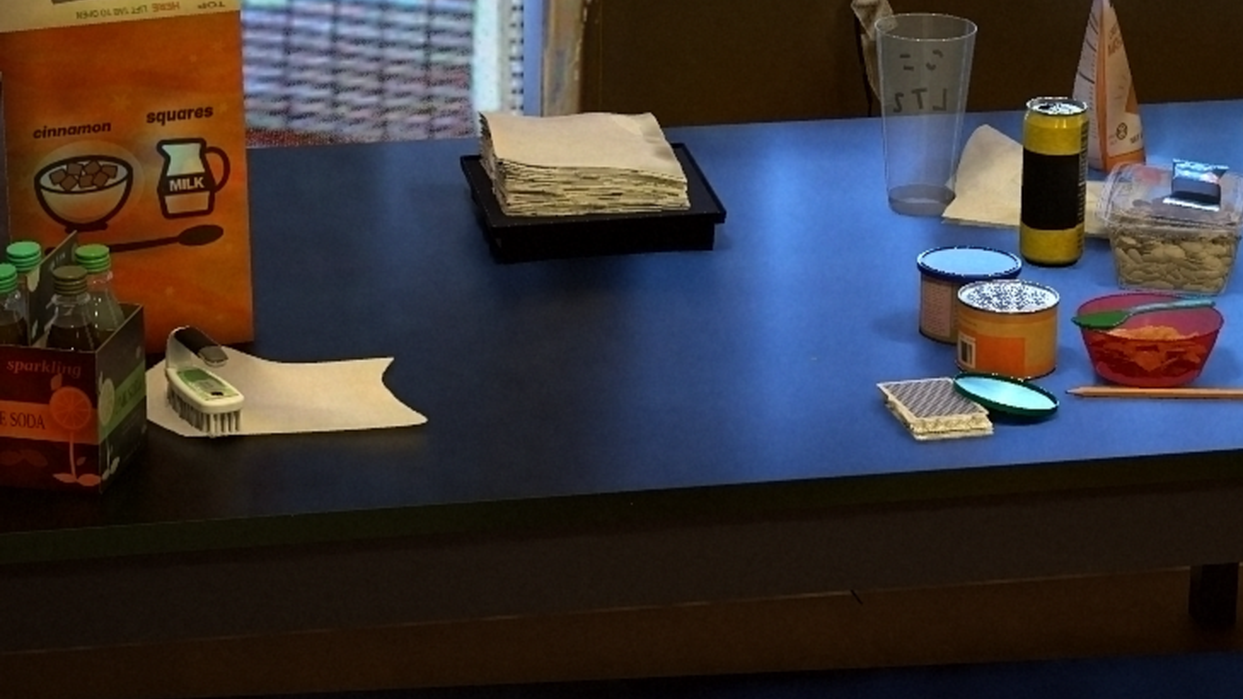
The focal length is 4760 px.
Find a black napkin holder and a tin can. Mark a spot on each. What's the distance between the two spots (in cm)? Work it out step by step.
Black napkin holder: at (602, 232), depth ≈ 420.2 cm
Tin can: at (991, 340), depth ≈ 391.3 cm
Gap across the image ≈ 34.8 cm
Depth gap = 420.2 − 391.3 = 28.9 cm
Straight-line distance = √(gap across the image² + depth gap²) = √(34.8² + 28.9²) = 45.2 cm
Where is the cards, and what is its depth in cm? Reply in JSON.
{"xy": [935, 391], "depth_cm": 385.2}
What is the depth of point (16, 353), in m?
3.599
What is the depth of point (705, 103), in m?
5.245
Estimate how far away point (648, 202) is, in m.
4.222
